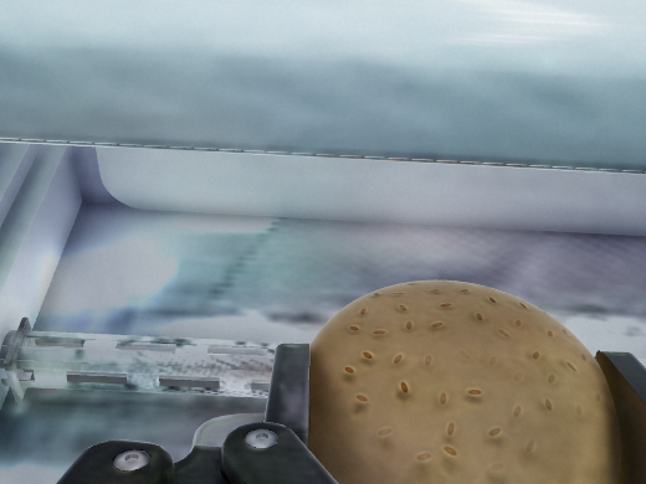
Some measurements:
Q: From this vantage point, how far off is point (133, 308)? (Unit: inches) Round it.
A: 10
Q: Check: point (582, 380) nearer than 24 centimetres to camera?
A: Yes.
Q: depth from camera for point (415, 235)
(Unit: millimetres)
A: 295
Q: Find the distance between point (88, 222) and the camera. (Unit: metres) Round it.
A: 0.29
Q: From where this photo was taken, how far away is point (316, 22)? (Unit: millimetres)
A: 65
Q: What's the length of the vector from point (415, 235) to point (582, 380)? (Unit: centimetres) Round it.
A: 15
